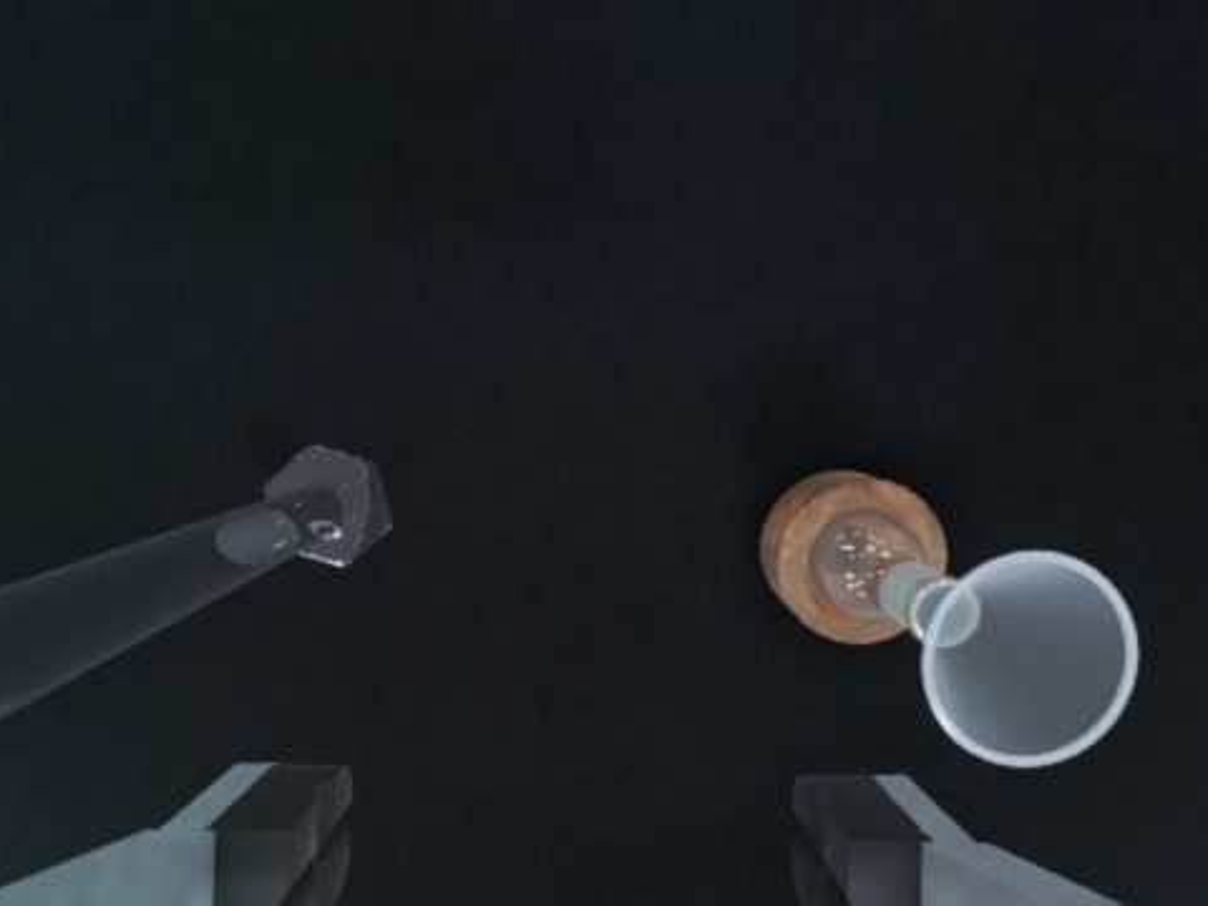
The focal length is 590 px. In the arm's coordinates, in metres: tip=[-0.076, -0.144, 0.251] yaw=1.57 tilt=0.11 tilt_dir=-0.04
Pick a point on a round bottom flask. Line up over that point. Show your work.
Round bottom flask: pixel (864, 567)
Going straight down, the gripper lands at: (585, 511)
Error right in the picture ≈ 0.117 m
Error up in the picture ≈ -0.010 m
Picture right, in the arm's axes = (cos(yaw), sin(yaw)) = (cos(1.57), sin(1.57)) = (0.001, 1.000)
Picture up, in the arm's axes = (-sin(yaw), cos(yaw)) = (-1.000, 0.001)
Move = error right · picture right + error up · picture up = 0.117 · (0.001, 1.000) + (-0.010) · (-1.000, 0.001) = (0.010, 0.117) m
Target = tip + move = (-0.076, -0.144) + (0.010, 0.117) = (-0.066, -0.027) m
Distance to move = √(0.010² + 0.117²) = 0.117 m
Lined up already (within 0.02 m)? 0.117 ≥ 0.02, so no
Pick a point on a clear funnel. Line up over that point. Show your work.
Clear funnel: pixel (1053, 660)
Going straight down, the gripper lands at: (585, 511)
Error right in the picture ≈ 0.150 m
Error up in the picture ≈ -0.021 m
Picture right, in the arm's axes = (cos(yaw), sin(yaw)) = (cos(1.57), sin(1.57)) = (0.001, 1.000)
Picture up, in the arm's axes = (-sin(yaw), cos(yaw)) = (-1.000, 0.001)
Move = error right · picture right + error up · picture up = 0.150 · (0.001, 1.000) + (-0.021) · (-1.000, 0.001) = (0.021, 0.150) m
Target = tip + move = (-0.076, -0.144) + (0.021, 0.150) = (-0.055, 0.006) m
Distance to move = √(0.021² + 0.150²) = 0.151 m
Lined up already (within 0.02 m)? 0.151 ≥ 0.02, so no
